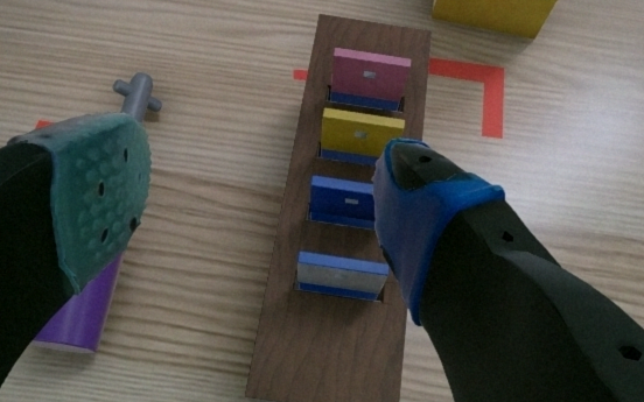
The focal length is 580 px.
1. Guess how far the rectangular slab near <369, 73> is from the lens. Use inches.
7.9
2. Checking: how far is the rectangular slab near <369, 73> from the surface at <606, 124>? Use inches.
5.8
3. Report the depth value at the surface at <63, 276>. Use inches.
4.0
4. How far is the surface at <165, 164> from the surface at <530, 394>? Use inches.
8.7
